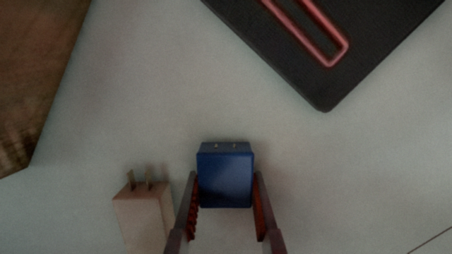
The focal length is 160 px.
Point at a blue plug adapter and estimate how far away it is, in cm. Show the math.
Location: (220, 179)
Opposite edges: (225, 141), (225, 208)
Span in the image = 208 - 141 = 67 px
Real span ≈ 4.6 cm
Distance = focal length * real span / span in the image = 160 * 4.6 / 67 = 11.0 cm
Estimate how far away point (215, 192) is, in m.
0.107
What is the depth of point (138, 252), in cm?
12.4
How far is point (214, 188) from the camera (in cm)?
10.6
